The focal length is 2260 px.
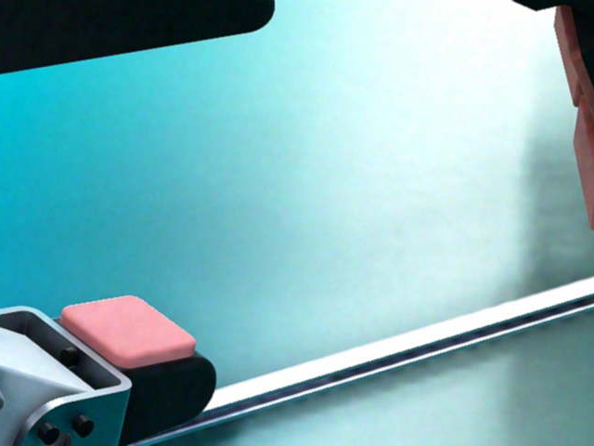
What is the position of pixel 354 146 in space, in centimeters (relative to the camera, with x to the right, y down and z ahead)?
(1.4, -1.8, 54.5)

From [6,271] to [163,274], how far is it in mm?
36

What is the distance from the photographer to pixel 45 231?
52.8cm

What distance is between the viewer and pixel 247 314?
506 millimetres

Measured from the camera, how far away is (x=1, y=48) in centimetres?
38.7

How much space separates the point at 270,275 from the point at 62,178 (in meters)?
0.061

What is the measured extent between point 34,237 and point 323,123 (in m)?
0.077

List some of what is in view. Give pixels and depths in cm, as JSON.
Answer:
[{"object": "long thin white rod", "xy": [586, 298], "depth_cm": 49.8}]

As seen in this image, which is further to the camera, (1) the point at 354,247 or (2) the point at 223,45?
(2) the point at 223,45

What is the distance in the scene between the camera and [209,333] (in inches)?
19.78

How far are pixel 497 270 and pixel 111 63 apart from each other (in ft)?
0.396

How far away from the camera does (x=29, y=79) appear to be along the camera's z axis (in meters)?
0.568

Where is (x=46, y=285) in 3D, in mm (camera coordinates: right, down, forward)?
(-57, 14, 515)

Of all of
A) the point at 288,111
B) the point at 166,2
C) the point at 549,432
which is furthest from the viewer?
the point at 288,111

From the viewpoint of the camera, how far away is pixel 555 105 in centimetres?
55.3

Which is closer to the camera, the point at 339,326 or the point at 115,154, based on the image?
the point at 339,326

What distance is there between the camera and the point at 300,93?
56.0 centimetres

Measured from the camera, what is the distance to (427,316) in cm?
50.3
